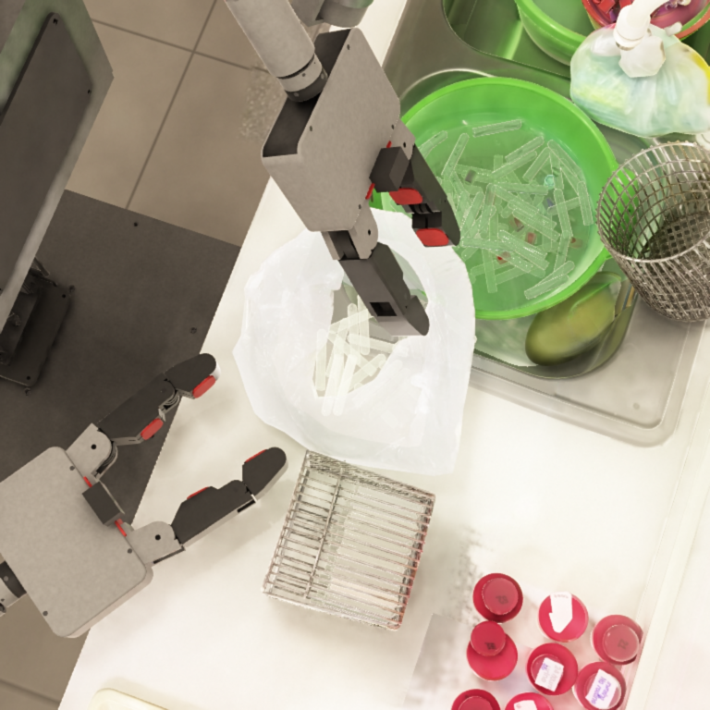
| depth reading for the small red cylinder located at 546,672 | 1.23 m. |
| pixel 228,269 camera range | 1.95 m. |
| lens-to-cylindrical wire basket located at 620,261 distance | 1.29 m. |
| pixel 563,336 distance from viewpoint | 1.46 m. |
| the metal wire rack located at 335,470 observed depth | 1.30 m. |
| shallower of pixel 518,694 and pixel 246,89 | Pixel 518,694. |
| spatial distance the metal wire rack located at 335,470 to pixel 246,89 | 1.41 m. |
